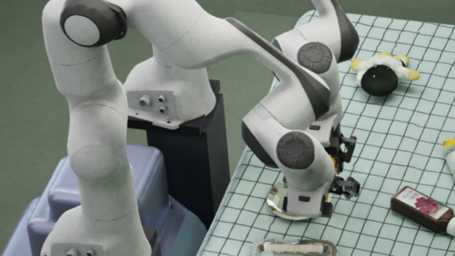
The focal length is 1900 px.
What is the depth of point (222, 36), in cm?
340.3
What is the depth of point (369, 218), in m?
3.927
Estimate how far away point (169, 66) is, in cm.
410.5
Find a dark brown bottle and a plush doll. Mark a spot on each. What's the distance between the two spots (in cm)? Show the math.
Dark brown bottle: at (432, 217), depth ≈ 386.4 cm
Plush doll: at (373, 73), depth ≈ 418.8 cm
Offset across the image ≈ 31.3 cm
Depth offset = 418.8 − 386.4 = 32.4 cm
Total distance = √(offset across the image² + depth offset²) = √(31.3² + 32.4²) = 45.0 cm
